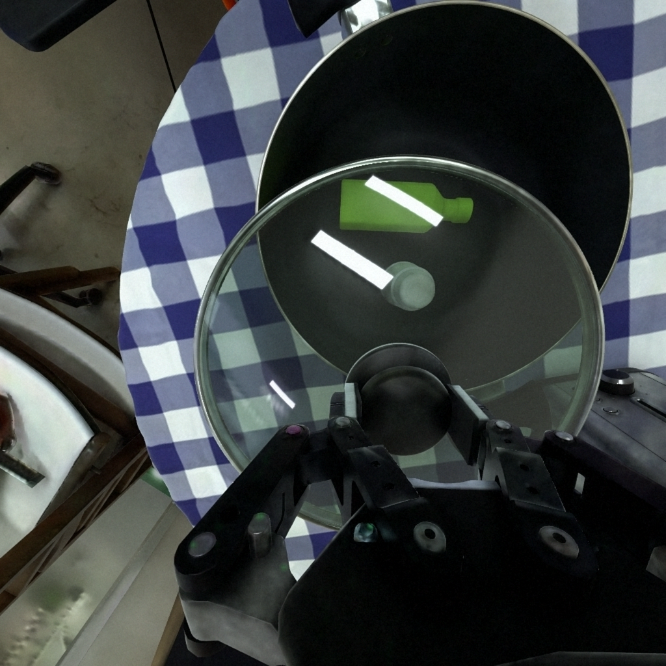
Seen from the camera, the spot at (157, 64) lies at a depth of 36.2 inches.
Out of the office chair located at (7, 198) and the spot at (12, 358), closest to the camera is the spot at (12, 358).
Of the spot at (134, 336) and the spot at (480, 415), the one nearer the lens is the spot at (480, 415).
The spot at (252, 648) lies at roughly 2.5 inches from the camera.
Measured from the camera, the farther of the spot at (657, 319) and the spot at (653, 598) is the spot at (657, 319).
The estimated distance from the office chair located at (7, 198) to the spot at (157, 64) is 23.2 inches.
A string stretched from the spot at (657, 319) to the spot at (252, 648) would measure 17.3 inches.
